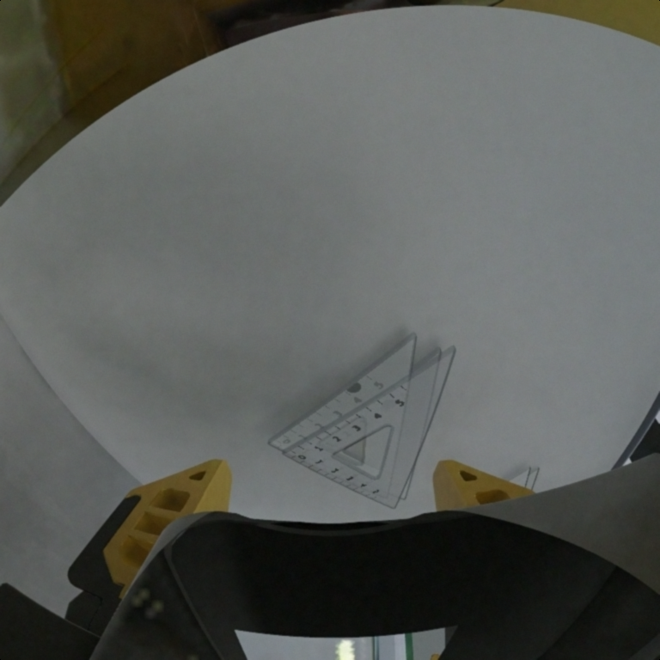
Need the farther of point x=413, y=500 and point x=129, y=287 from the camera. -> point x=413, y=500
For my depth test, please say which of point x=245, y=258 and the stacked small set square located at x=357, y=391 is the farther object. -> stacked small set square located at x=357, y=391
What's the depth to point x=553, y=564 (centimetres)? Digits only. -> 1.6
how far is it point x=245, y=258 to the stacked small set square located at x=357, y=391
Give it in centimetres. Digits only. -> 5.7
How far is point x=240, y=479 from where the picture was taken (centimetres)? Digits only. -> 15.4
